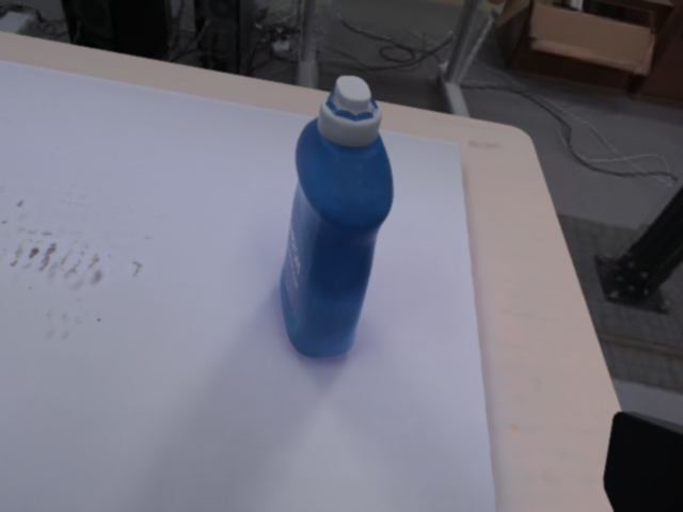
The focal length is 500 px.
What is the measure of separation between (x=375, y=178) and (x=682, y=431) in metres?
0.210

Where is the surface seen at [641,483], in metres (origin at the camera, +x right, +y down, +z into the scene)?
(0.043, 0.032, 0.071)

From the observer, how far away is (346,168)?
0.849 ft

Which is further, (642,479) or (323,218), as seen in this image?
(323,218)

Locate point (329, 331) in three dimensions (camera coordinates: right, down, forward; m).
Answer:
(-0.008, 0.050, 0.330)

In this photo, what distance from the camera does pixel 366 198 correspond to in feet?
0.853

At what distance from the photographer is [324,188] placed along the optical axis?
0.261 metres

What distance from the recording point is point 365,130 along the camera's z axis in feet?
0.852

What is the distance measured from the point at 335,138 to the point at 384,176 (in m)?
0.033

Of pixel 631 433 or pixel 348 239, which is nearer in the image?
pixel 631 433

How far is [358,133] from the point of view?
26.0cm

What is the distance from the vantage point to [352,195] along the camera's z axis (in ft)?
0.848

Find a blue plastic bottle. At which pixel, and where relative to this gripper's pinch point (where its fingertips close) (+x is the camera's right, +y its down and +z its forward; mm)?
(338, 219), offset (6, -50, 180)

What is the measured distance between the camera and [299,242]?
31.3 centimetres

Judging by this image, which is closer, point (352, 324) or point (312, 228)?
point (312, 228)

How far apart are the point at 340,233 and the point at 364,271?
0.043 meters

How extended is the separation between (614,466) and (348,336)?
0.267 m

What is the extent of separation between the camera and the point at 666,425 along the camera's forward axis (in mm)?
68
